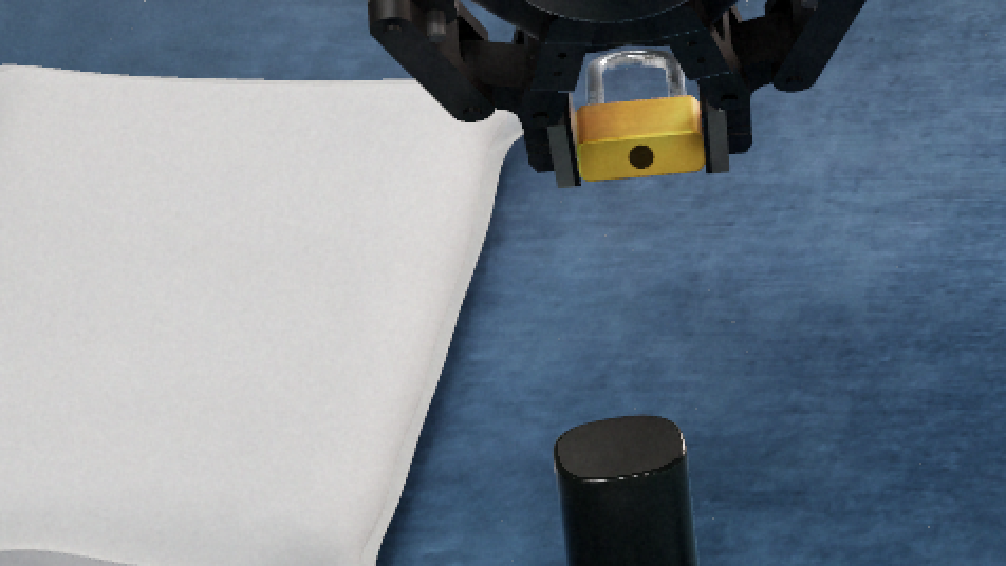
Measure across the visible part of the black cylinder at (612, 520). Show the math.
Actual size: about 3.7 cm
Edge pixels: (562, 526), (692, 511)
Size in the image = sqrt((692 - 562)^2 + (526 - 511)^2) = 131 px
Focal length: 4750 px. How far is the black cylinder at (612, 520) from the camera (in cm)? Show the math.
Distance from the camera = focal length * actual size / size in the image = 4750 * 3.7 / 131 = 134.2 cm
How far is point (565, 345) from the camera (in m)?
1.465
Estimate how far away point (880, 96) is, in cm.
157.4
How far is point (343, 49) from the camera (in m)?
1.615
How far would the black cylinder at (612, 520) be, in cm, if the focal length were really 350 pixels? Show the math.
Distance from the camera = focal length * actual size / size in the image = 350 * 3.7 / 131 = 9.9 cm
